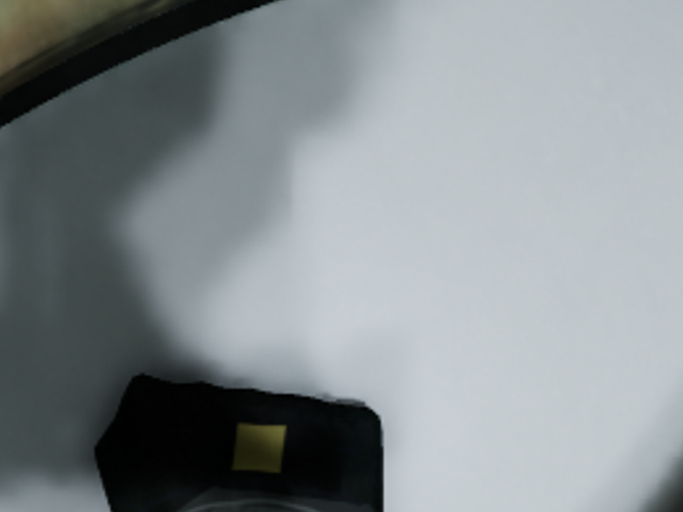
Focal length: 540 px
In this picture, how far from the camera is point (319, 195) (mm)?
about 202 mm
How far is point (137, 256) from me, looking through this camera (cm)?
about 18.8 cm
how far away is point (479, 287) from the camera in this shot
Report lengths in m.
about 0.209 m
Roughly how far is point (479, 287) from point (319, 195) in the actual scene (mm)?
about 72 mm
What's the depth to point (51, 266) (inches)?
about 7.2 in
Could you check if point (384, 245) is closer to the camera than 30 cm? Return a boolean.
true
